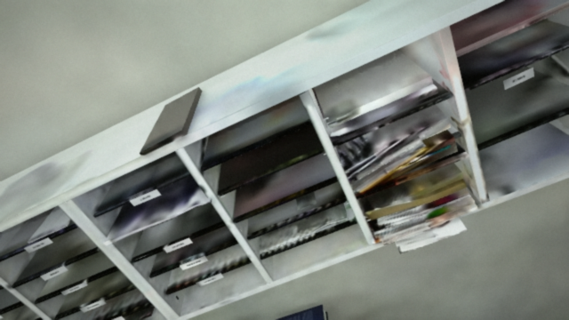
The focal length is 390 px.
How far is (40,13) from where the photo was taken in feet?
2.815

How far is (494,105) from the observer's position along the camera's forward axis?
0.829 metres

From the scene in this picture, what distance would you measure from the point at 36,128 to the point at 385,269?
1.133m

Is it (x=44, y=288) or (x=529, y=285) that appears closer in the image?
(x=44, y=288)

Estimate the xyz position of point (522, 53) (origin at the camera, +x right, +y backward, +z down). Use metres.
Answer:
(0.429, -0.695, -0.192)

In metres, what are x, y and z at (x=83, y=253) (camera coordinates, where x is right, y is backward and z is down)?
(-0.424, -0.811, 0.198)

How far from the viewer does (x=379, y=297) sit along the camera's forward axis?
1.384m

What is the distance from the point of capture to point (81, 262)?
3.040 feet

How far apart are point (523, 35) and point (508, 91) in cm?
13.9

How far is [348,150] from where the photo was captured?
31.39 inches

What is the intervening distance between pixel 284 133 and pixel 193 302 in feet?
1.672

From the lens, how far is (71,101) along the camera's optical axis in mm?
962

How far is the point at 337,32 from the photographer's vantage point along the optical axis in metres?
0.790

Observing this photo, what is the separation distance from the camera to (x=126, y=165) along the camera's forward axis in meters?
0.708

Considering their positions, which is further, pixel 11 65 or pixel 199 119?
pixel 11 65

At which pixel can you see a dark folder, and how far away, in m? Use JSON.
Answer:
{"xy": [165, 131], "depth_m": 0.721}

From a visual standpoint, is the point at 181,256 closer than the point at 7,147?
Yes

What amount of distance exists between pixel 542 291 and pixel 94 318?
1498mm
